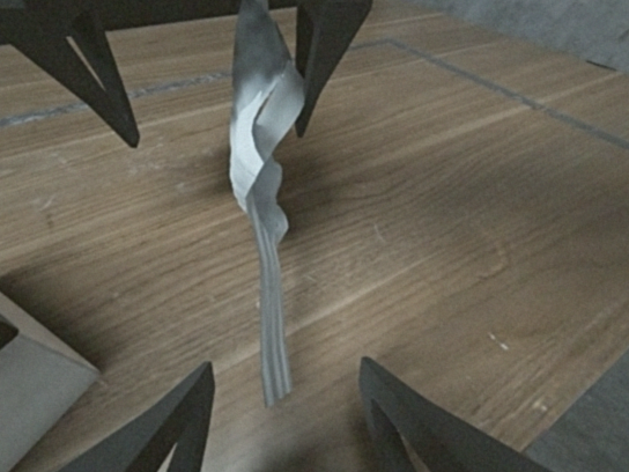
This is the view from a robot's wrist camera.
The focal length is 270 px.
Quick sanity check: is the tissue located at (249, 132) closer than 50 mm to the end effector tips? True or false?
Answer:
false
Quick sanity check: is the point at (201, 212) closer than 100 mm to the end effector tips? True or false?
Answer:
false
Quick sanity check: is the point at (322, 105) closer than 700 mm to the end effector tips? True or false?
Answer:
true
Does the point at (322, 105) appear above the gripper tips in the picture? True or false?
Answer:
true
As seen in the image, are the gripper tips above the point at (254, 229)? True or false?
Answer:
false
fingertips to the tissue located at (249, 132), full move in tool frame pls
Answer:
left by 14 mm, up by 87 mm and forward by 42 mm
